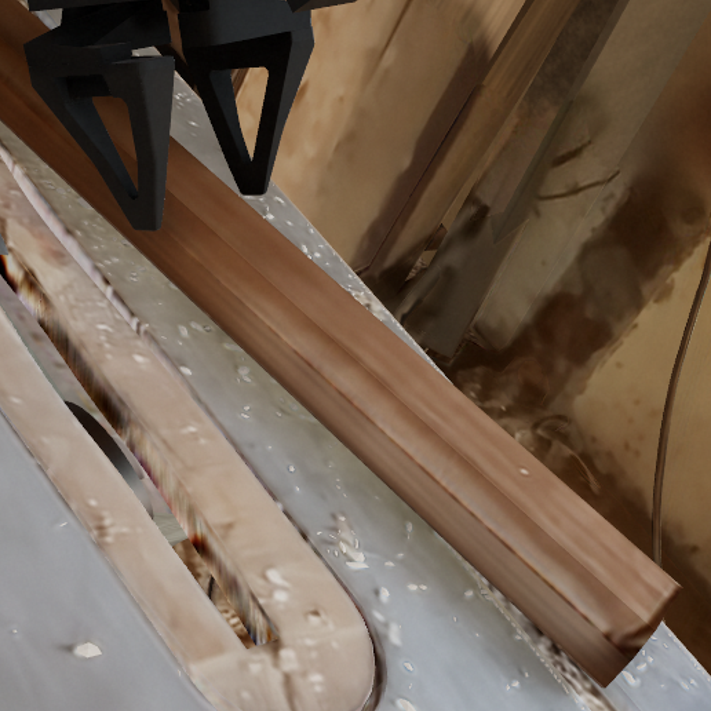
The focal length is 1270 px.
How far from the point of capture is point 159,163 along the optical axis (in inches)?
20.82

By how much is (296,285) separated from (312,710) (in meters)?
0.193

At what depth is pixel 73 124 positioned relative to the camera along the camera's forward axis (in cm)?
53.7

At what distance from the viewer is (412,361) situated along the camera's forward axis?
0.559 m

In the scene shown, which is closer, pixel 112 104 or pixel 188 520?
pixel 188 520

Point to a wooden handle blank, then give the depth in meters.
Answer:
(565, 557), 0.509 meters

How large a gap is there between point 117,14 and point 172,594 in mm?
256

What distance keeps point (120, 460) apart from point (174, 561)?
82 millimetres

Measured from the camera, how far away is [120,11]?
554 millimetres

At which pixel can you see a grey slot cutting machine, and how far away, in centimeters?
(120, 390), 52.1 centimeters

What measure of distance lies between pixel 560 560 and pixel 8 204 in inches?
11.42

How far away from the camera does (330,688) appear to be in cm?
46.0

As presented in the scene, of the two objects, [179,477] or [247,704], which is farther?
[179,477]

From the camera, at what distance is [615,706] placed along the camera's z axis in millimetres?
527

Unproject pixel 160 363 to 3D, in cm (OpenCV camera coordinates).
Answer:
(-8.4, 0.3, 54.4)

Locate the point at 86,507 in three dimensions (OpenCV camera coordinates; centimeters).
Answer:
(-10.0, 5.7, 47.0)

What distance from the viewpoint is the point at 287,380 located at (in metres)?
0.550

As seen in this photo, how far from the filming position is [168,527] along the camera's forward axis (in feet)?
2.012

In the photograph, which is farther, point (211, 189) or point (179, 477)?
point (211, 189)
